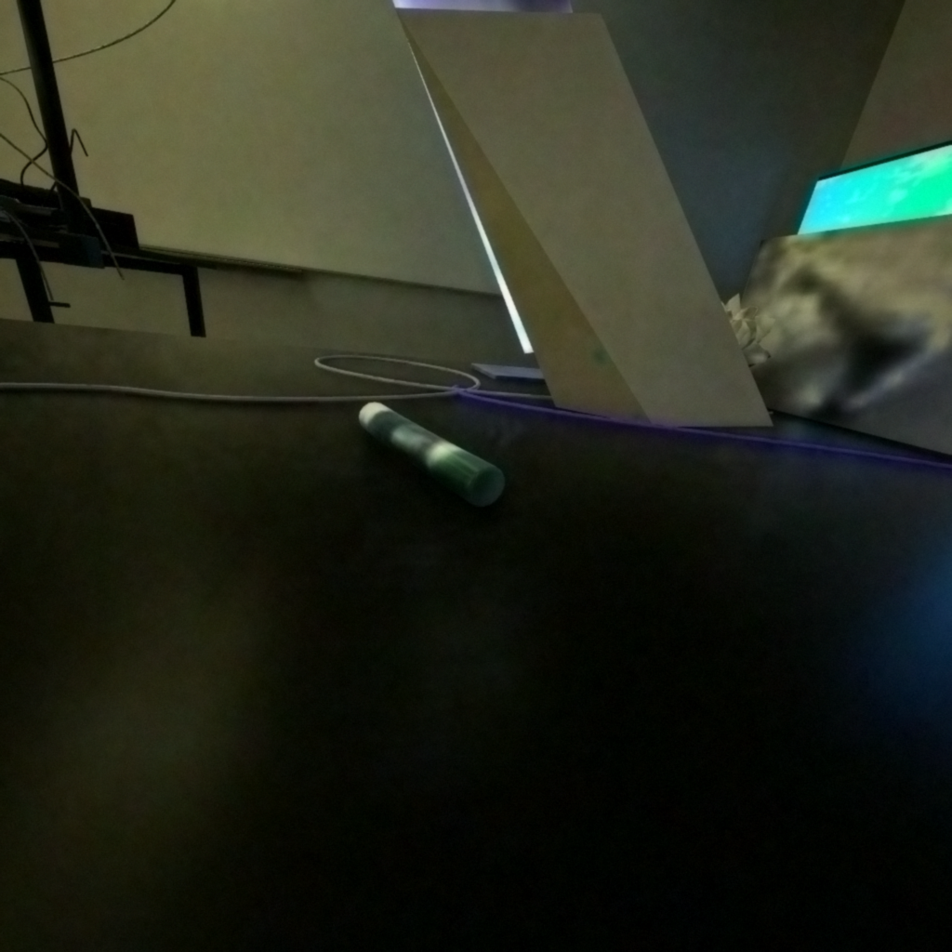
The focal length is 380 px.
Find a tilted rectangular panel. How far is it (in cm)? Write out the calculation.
Pixel: (625, 276)
Endpoints: (487, 253), (668, 177)
Apparent span = √((668 - 487)² + (253 - 177)²) = 196 px
Actual span ≈ 15.0 cm
Depth = focal length × actual span / apparent span = 380 × 15.0 / 196 = 29.1 cm
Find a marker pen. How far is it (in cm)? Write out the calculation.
Pixel: (436, 451)
Endpoints: (420, 468), (440, 437)
Apparent span = √((440 - 420)² + (468 - 437)²) = 37 px
Actual span ≈ 1.7 cm
Depth = focal length × actual span / apparent span = 380 × 1.7 / 37 = 17.5 cm
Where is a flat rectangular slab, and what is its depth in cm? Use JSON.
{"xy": [502, 376], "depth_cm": 48.0}
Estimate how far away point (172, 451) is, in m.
0.174
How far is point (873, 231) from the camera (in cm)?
39.6
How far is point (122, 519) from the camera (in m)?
0.122
